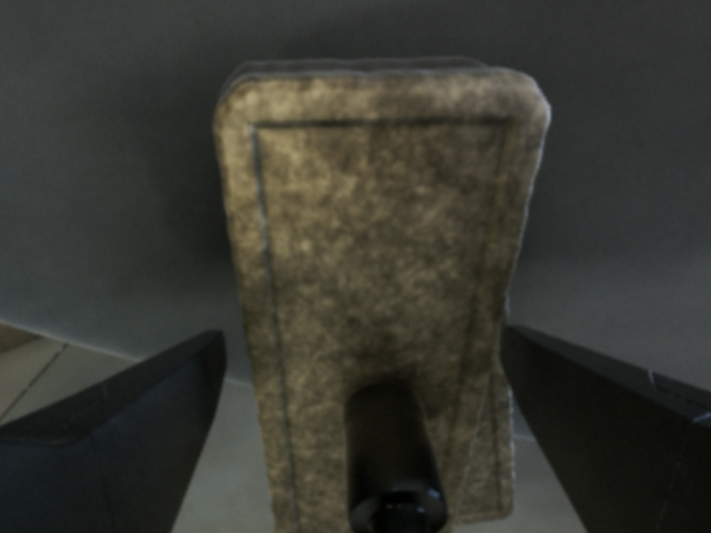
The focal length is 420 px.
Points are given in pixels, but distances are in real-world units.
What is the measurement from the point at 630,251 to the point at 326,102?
13.1cm

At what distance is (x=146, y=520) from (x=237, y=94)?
0.229 feet

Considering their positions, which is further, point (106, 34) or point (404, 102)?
point (106, 34)

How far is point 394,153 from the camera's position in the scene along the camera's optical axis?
0.066 metres

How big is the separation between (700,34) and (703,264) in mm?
74

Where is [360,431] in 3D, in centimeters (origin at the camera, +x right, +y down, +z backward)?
(0.1, 3.2, -8.0)

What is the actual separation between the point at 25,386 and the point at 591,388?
3.235ft

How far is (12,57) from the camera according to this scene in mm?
105

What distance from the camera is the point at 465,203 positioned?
0.071 meters

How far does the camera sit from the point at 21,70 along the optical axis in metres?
0.107

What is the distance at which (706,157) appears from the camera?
0.442ft

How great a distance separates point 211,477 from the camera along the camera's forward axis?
16.23 inches

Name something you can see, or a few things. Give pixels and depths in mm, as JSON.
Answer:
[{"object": "black marker cap", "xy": [391, 473], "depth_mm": 70}, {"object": "eraser", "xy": [326, 230], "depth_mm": 71}]

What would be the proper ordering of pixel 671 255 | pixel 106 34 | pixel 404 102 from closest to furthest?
pixel 404 102, pixel 106 34, pixel 671 255

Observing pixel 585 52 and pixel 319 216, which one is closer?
pixel 319 216

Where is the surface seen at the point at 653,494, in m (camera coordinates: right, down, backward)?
(0.045, 0.034, -0.065)

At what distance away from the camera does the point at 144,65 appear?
0.360 feet

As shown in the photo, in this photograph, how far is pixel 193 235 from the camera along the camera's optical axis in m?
0.133
